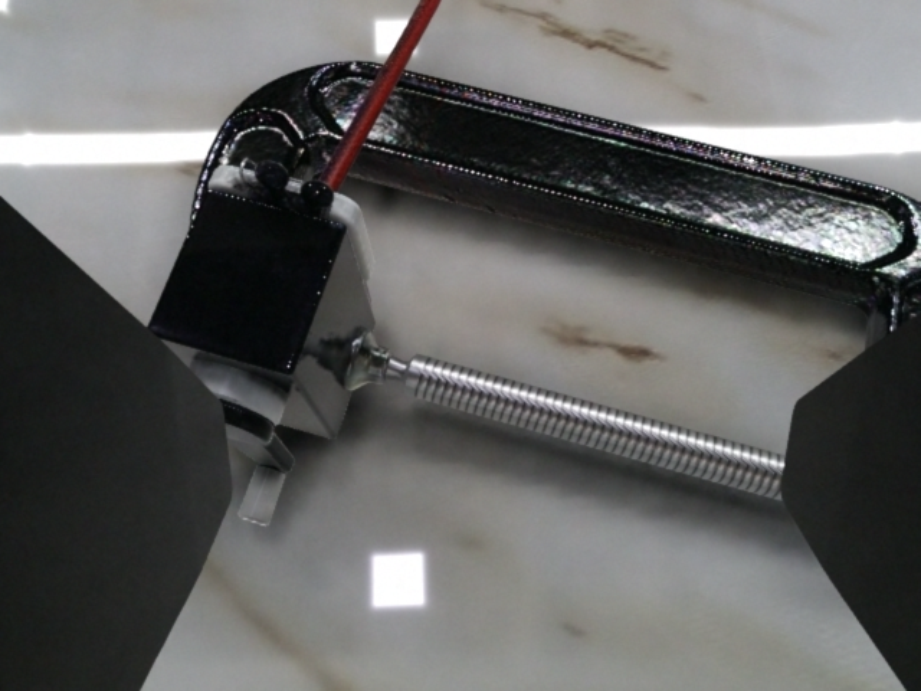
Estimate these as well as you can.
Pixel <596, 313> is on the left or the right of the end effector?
Right!
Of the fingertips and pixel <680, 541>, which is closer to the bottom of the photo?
Pixel <680, 541> is nearer the bottom of the photo than the fingertips.
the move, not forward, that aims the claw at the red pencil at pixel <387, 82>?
Move 31 mm to the left and 6 mm up to align with the red pencil at pixel <387, 82>.
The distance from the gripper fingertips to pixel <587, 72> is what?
The fingertips are 318 mm from pixel <587, 72>.
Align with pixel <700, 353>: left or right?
The answer is right.
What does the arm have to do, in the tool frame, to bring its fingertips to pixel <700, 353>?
The TCP reaches pixel <700, 353> after a tool-frame translation of 83 mm to the right, 87 mm down and 219 mm forward.
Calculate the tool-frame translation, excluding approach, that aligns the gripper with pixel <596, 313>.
The alignment correction needed for pixel <596, 313> in the end effector's frame is 46 mm to the right and 76 mm down.
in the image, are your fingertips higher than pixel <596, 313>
No.
